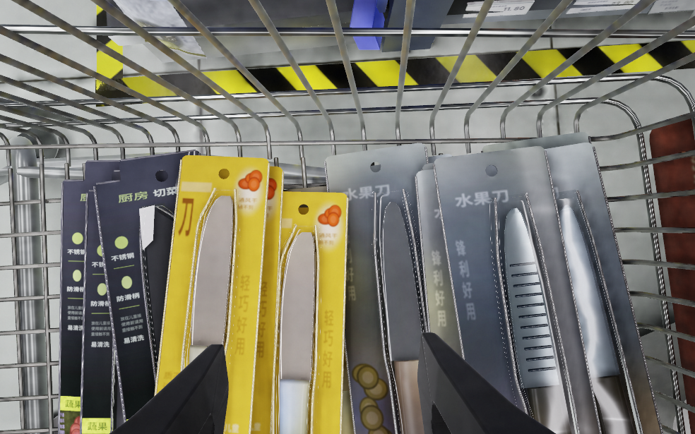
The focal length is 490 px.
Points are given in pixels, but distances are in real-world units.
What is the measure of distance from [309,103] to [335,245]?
526 millimetres

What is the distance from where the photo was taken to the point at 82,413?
35.5 centimetres

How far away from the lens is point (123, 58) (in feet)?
0.77

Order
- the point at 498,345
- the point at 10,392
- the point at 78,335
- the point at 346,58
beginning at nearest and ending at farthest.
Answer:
the point at 346,58
the point at 498,345
the point at 78,335
the point at 10,392

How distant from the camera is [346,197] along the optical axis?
1.172ft

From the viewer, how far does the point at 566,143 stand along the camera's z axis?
1.165 feet

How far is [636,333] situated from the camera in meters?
0.33

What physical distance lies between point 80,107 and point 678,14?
94.9 centimetres

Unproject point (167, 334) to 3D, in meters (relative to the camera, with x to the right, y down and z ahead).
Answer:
(-0.122, 0.080, 0.328)

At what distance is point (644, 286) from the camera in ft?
2.74

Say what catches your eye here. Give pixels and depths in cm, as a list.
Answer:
- yellow knife packet (317, 238): 35.0 cm

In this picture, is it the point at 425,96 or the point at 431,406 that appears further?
the point at 425,96

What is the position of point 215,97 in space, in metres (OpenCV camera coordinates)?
(-0.085, -0.077, 0.306)

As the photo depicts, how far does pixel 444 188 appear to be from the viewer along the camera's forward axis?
1.079 ft

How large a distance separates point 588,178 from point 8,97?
14.82 inches

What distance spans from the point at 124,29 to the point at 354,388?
0.895 ft

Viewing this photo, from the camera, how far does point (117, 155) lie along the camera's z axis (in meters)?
0.69

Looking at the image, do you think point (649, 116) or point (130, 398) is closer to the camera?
point (130, 398)
